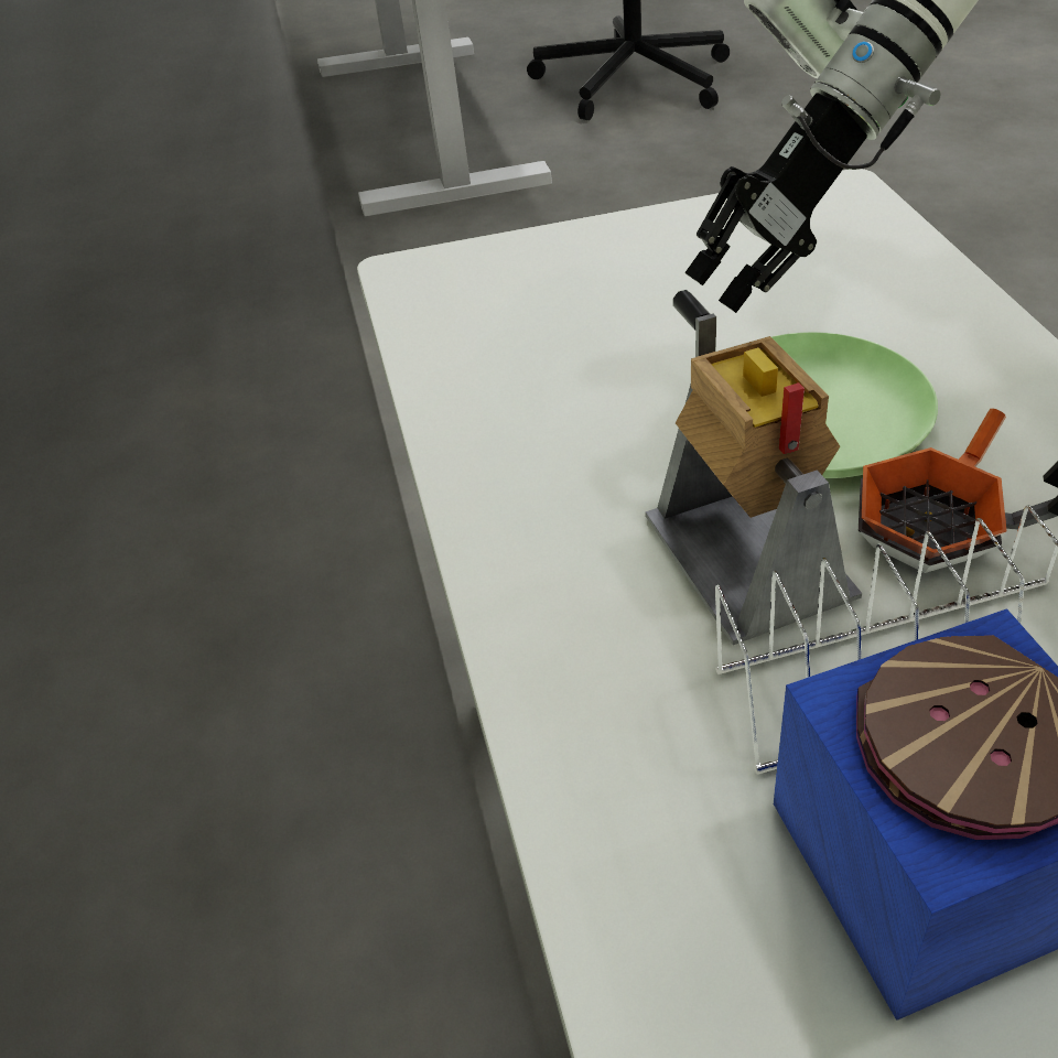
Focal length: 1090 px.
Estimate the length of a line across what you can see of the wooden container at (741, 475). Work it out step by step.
True span: about 19.6 cm
Opposite edges: (723, 349), (764, 633)
Span in pixels = sqrt((764 - 723)^2 + (633 - 349)^2) = 287 px
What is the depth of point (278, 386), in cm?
226.8
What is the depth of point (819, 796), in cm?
58.0
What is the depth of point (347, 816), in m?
1.516
